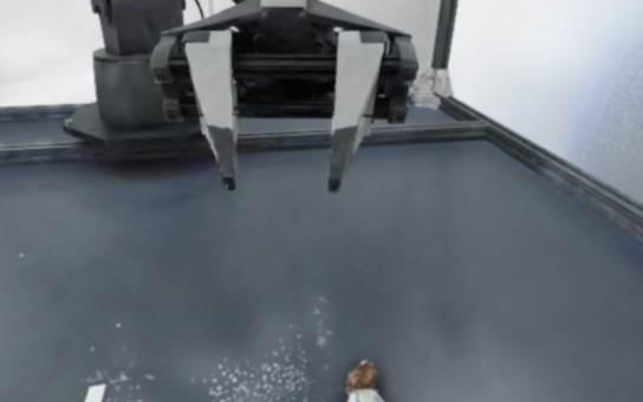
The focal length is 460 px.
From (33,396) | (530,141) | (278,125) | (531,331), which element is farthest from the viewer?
(278,125)

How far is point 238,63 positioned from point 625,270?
32.3 centimetres

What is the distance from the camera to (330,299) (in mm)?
319

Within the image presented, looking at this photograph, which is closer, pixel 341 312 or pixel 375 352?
pixel 375 352

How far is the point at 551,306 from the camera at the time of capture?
0.32 m

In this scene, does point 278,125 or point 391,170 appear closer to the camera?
point 391,170

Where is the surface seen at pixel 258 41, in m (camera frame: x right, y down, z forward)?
(-0.038, -0.093, 0.271)

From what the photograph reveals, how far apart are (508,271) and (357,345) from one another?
0.15m

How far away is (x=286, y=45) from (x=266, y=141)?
0.29 metres

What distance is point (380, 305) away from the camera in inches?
12.43

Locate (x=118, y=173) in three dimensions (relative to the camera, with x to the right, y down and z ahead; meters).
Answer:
(-0.229, -0.031, 0.501)

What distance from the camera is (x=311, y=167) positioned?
528 millimetres

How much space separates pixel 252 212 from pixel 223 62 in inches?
8.03

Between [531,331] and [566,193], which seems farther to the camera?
[566,193]

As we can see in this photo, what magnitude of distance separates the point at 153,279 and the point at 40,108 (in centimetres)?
47.7

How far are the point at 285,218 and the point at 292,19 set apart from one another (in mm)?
196

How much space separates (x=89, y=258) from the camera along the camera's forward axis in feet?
1.16

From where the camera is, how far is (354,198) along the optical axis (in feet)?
1.51

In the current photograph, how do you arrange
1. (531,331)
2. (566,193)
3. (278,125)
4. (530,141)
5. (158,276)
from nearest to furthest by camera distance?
1. (531,331)
2. (158,276)
3. (566,193)
4. (530,141)
5. (278,125)

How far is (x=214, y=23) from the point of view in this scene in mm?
267

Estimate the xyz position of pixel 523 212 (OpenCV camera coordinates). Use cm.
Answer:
(18.6, 1.1, 44.4)

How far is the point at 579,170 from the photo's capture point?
0.48 m

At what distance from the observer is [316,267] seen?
0.35 m
